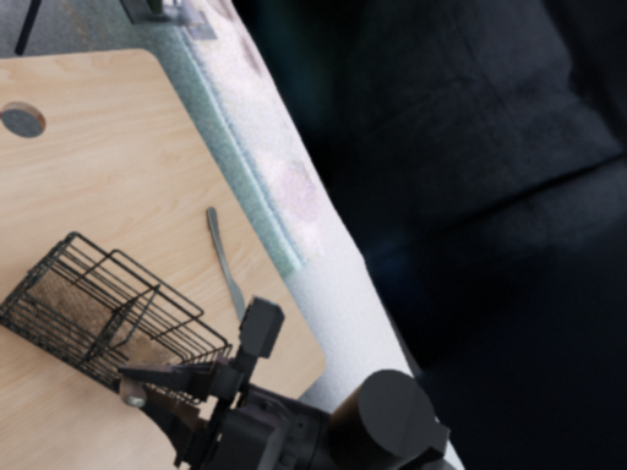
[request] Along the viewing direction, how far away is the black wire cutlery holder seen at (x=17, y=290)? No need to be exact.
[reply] 0.4 m
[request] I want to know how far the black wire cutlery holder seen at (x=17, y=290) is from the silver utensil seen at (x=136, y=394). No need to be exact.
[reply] 0.2 m
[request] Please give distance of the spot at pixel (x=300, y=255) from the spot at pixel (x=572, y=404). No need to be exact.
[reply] 0.9 m
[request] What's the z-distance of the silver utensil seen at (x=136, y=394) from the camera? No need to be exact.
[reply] 0.3 m
